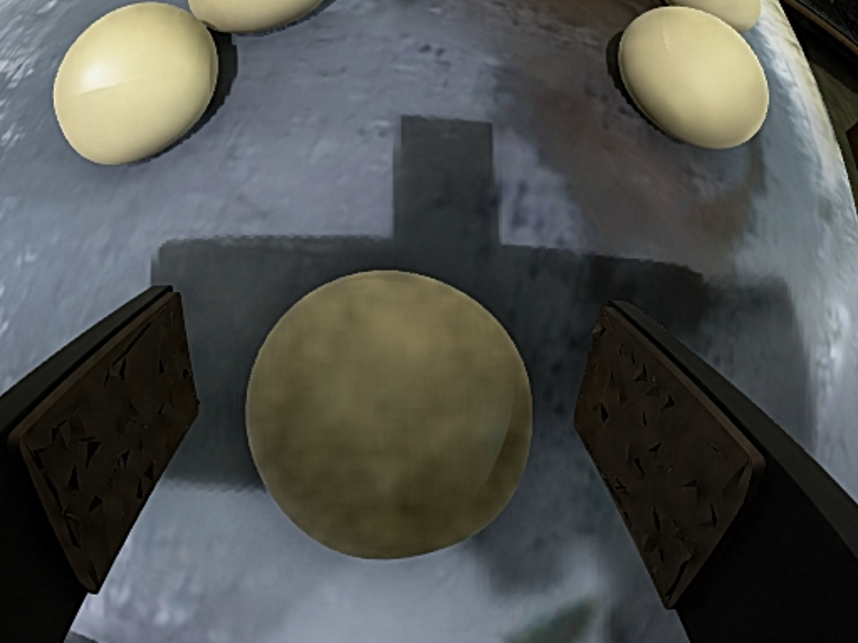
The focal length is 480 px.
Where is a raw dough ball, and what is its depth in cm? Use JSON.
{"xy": [387, 395], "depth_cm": 7.4}
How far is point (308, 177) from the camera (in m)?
0.126
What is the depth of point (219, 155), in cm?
12.8
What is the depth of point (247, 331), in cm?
11.8
